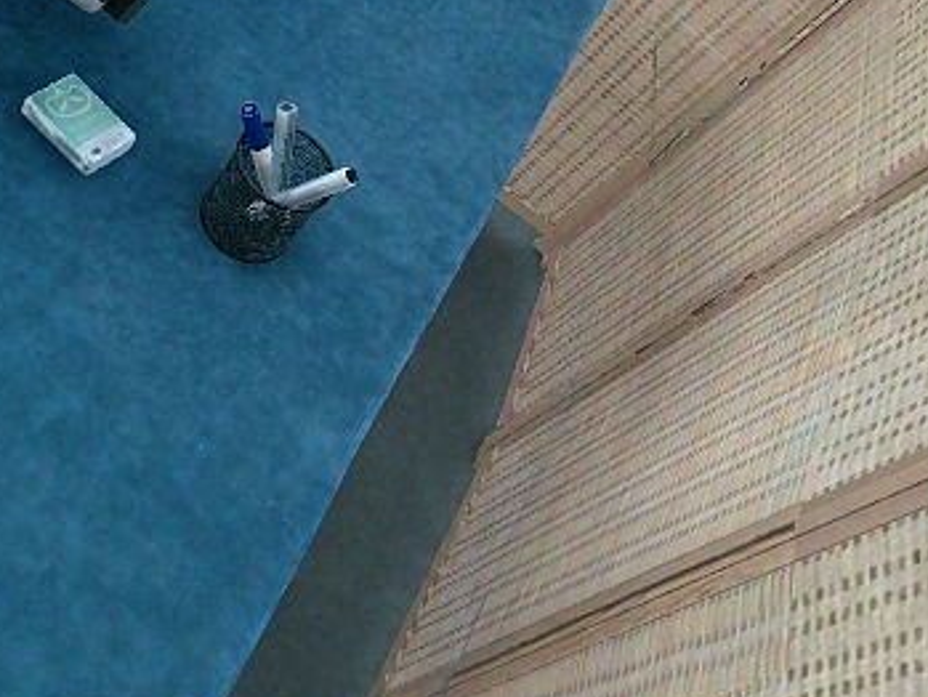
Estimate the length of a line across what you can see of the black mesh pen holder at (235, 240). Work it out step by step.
Actual size: about 8.1 cm
Edges: (215, 179), (294, 236)
Apparent size = sqrt((294 - 215)^2 + (236 - 179)^2) = 97 px
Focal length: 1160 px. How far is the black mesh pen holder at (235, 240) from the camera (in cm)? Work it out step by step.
Depth = focal length * actual size / apparent size = 1160 * 8.1 / 97 = 96.9 cm
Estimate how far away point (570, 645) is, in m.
1.24
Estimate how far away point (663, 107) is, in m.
1.98
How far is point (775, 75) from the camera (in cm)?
182.4
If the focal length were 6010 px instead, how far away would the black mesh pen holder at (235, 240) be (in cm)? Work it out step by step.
Depth = focal length * actual size / apparent size = 6010 * 8.1 / 97 = 501.9 cm
